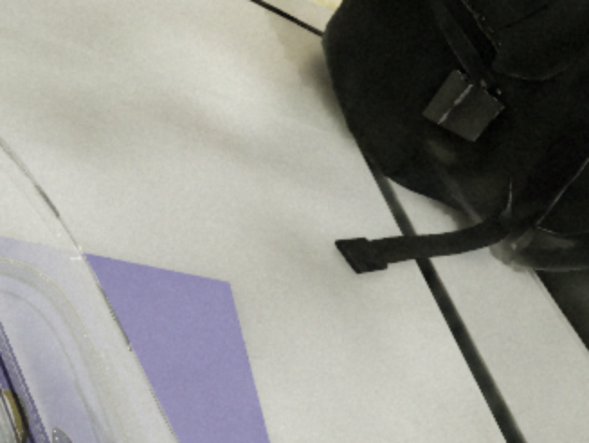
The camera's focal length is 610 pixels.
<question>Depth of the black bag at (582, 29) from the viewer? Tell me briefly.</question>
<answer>52.3 cm from the camera.</answer>
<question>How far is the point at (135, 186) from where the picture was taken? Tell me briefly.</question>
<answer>40.8 cm or so.</answer>
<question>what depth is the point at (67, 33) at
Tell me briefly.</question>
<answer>The camera is 49.4 cm from the point at (67, 33).</answer>
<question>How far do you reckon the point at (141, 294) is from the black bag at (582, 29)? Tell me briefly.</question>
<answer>Approximately 39.8 cm.</answer>
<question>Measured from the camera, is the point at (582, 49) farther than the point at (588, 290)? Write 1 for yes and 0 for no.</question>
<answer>0</answer>
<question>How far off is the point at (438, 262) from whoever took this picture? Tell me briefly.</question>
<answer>Close to 57.2 cm.</answer>
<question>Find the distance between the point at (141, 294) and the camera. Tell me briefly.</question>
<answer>I'd say 34.2 cm.</answer>
